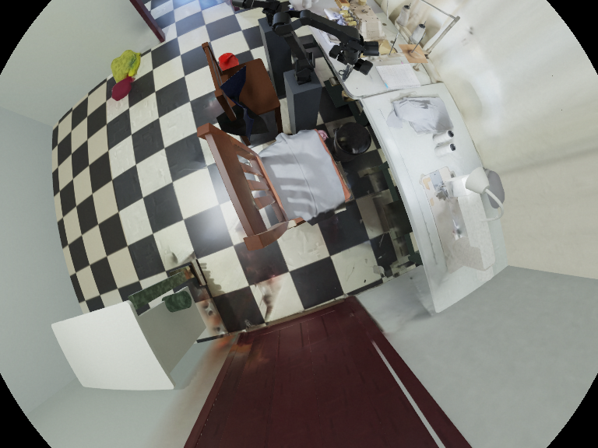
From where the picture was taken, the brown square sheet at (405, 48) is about 748 millimetres away.
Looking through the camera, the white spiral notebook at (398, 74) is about 890 millimetres away.
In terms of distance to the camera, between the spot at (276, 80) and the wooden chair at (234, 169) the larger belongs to the spot at (276, 80).
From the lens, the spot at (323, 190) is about 1141 millimetres away.
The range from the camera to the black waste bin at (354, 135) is 1553 millimetres.
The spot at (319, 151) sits 1174 millimetres from the camera.
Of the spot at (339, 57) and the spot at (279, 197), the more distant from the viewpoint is the spot at (279, 197).
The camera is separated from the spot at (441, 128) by 894 millimetres.
